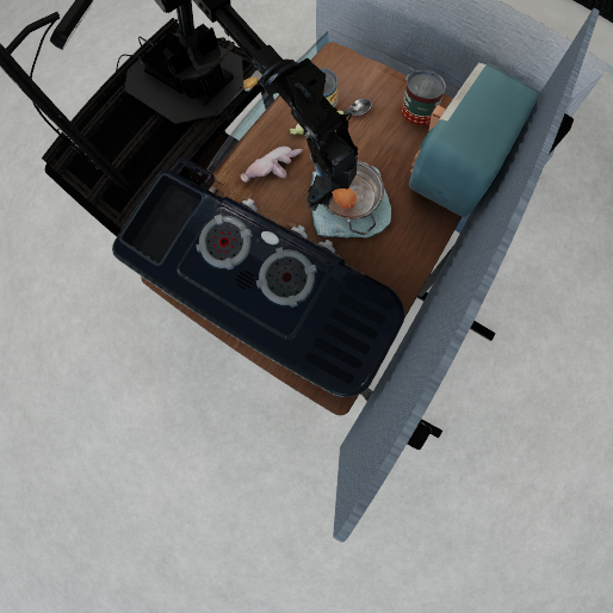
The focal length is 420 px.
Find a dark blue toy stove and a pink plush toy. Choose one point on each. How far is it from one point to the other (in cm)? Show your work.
Dark blue toy stove: pixel (293, 326), depth ≈ 56.7 cm
Pink plush toy: pixel (262, 169), depth ≈ 65.1 cm
Offset across the image ≈ 25.0 cm
Depth offset = 65.1 − 56.7 = 8.4 cm
Straight-line distance = √(offset across the image² + depth offset²) = √(25.0² + 8.4²) = 26.4 cm
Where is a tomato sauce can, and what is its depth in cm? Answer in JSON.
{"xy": [420, 106], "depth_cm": 65.4}
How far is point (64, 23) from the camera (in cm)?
36.5
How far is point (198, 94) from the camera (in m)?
0.71
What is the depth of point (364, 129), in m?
0.70
